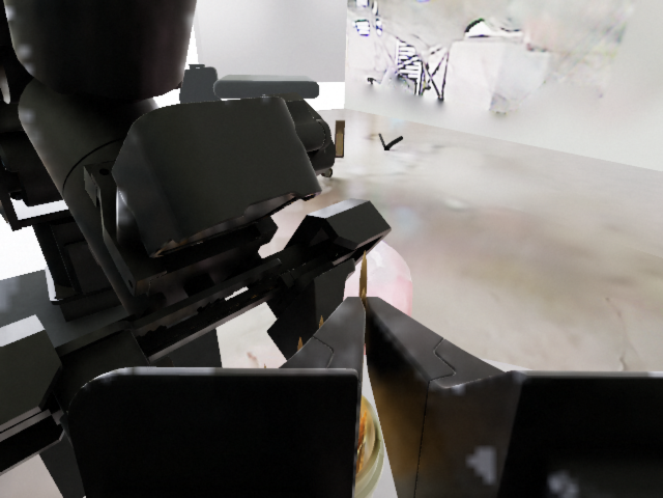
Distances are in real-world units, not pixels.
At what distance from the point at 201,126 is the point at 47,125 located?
102mm

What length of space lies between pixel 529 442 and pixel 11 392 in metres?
0.112

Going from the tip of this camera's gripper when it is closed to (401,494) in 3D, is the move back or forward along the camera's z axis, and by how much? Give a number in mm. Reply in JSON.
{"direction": "back", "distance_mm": 37}

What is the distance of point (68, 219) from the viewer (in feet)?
0.864

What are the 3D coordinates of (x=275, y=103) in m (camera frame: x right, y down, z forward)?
(-0.017, -0.043, 0.109)

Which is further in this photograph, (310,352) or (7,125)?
(7,125)

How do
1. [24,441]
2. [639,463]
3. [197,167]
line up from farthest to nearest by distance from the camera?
[24,441] → [197,167] → [639,463]

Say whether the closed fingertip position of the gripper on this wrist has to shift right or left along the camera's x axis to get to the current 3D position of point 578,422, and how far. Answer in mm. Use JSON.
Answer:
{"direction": "right", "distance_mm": 17}

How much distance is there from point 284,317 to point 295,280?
0.072 feet

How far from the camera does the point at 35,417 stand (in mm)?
112

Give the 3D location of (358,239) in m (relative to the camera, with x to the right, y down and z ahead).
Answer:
(0.013, -0.005, 0.174)

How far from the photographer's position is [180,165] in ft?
0.293

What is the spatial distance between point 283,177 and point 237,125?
1.8 cm

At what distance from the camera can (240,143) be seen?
0.099m

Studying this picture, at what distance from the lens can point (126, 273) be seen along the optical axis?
0.121m

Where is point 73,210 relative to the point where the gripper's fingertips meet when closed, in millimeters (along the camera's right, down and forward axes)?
(-113, -35, 38)

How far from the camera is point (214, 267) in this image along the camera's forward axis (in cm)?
15.9

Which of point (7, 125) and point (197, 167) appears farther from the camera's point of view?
point (7, 125)

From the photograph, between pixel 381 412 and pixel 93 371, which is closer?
pixel 381 412

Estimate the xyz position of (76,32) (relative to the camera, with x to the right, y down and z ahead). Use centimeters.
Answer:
(-7.7, -6.5, 11.2)

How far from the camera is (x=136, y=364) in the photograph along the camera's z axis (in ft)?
0.374

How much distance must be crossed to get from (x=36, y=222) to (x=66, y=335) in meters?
0.083

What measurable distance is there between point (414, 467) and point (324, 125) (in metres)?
0.099

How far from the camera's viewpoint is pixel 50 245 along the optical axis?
0.268 meters

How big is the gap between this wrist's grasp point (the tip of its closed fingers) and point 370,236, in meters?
0.072

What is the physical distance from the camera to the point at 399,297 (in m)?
0.486

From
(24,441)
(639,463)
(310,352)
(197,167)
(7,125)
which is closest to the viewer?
(639,463)
